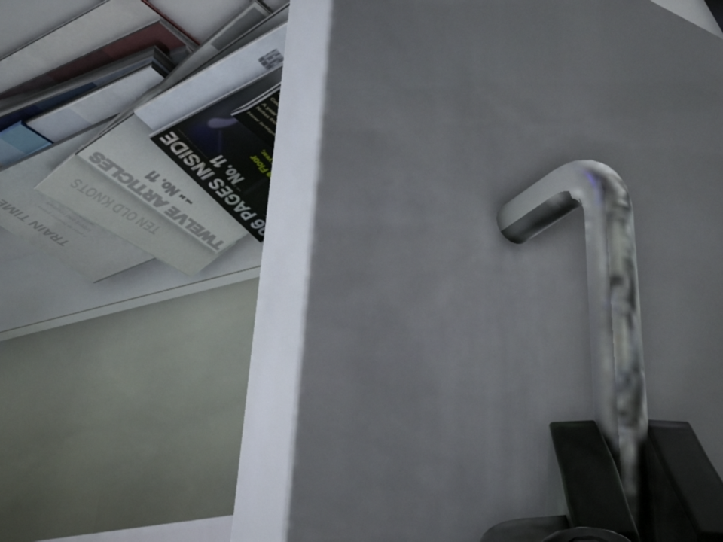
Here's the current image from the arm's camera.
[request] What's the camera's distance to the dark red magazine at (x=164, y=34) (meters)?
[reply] 1.002
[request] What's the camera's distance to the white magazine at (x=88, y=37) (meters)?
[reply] 1.020
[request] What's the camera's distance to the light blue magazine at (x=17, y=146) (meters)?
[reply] 1.080
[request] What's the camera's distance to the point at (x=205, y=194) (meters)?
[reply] 1.101
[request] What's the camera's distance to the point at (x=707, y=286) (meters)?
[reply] 0.228
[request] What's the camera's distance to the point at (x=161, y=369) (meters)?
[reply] 1.227
